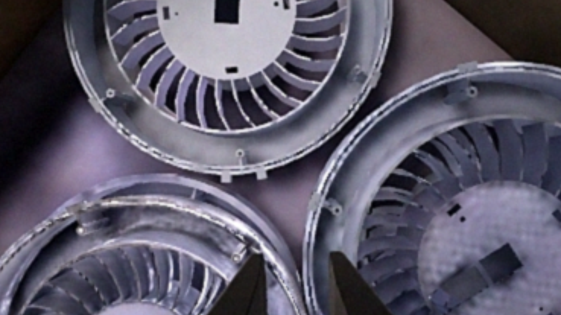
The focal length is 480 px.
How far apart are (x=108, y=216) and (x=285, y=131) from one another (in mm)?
102

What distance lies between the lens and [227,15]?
0.280 metres

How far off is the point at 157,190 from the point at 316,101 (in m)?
0.105

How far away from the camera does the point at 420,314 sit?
0.640ft

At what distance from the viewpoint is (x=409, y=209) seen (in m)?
0.226

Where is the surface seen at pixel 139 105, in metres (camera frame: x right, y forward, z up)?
(-0.077, 0.267, 0.027)

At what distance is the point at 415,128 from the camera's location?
21.8 cm

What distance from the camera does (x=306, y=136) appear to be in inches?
10.41

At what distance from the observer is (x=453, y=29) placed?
277 mm

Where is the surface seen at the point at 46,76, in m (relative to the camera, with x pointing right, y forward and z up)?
(-0.136, 0.283, 0.046)

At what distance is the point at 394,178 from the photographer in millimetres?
278

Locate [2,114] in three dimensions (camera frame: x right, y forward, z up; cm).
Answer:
(-16.2, 28.4, 2.4)

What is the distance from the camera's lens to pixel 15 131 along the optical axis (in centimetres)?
28.3

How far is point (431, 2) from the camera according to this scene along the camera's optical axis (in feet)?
0.909
